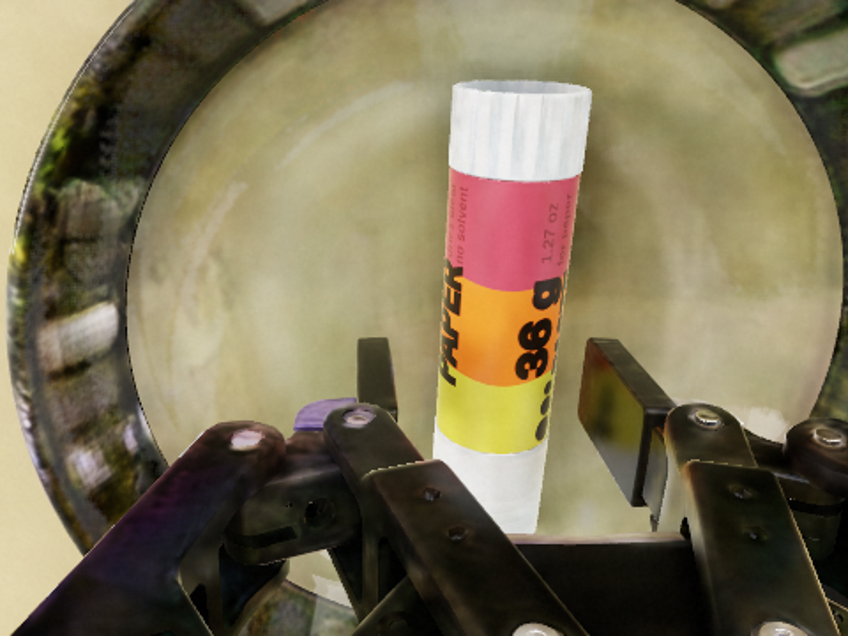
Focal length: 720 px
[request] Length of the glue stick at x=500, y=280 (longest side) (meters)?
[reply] 0.087
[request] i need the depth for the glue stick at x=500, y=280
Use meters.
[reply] 0.156
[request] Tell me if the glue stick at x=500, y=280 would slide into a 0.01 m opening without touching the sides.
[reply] No
